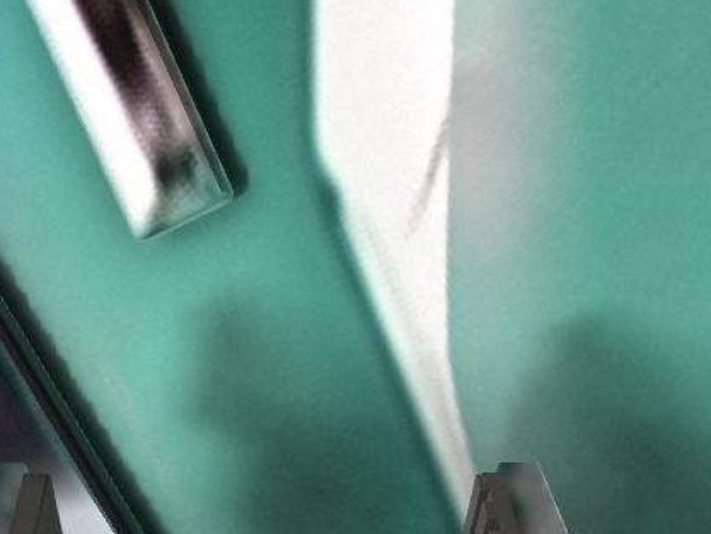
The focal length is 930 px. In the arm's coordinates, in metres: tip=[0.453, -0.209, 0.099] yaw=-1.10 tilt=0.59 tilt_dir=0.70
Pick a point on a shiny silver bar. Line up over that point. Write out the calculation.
Shiny silver bar: pixel (150, 159)
Where the gripper would land: (294, 445)
Offset right in the image ~ -0.022 m
Offset up in the image ~ 0.046 m
Image right, in the arm's axes = (cos(yaw), sin(yaw)) = (cos(-1.10), sin(-1.10)) = (0.454, -0.891)
Image up, in the arm's axes = (-sin(yaw), cos(yaw)) = (0.891, 0.454)
Move = offset right * image right + offset up * image up = -0.022 * (0.454, -0.891) + 0.046 * (0.891, 0.454) = (0.031, 0.040) m
Target = tip + move = (0.453, -0.209) + (0.031, 0.040) = (0.484, -0.169) m
Distance to move = sqrt(0.031**2 + 0.040**2) = 0.051 m
Lined up before moving (within 0.02 m)? 0.051 >= 0.02, so no
